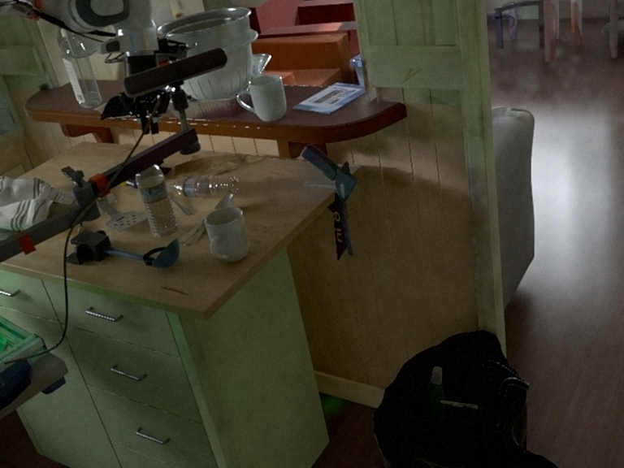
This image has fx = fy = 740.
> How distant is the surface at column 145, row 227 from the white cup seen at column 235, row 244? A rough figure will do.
Around 0.4 m.
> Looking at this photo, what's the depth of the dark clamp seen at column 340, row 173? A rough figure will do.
Roughly 1.8 m.
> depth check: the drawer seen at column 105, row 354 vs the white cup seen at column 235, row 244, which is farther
That would be the drawer.
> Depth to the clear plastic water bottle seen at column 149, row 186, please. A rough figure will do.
Around 1.7 m.
